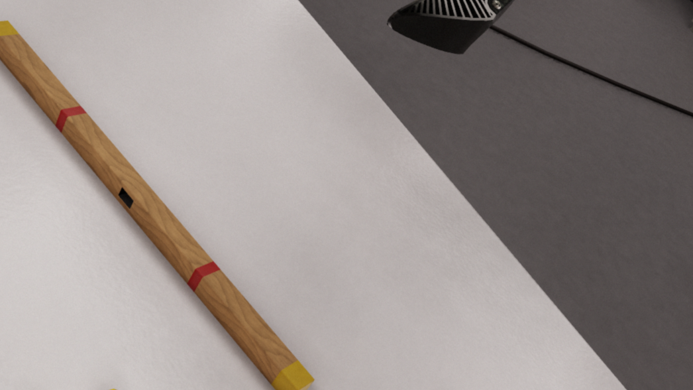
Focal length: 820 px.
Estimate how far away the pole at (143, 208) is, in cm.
43.4
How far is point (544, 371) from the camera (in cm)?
52.5
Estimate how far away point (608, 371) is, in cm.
55.9
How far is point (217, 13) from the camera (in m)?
0.634
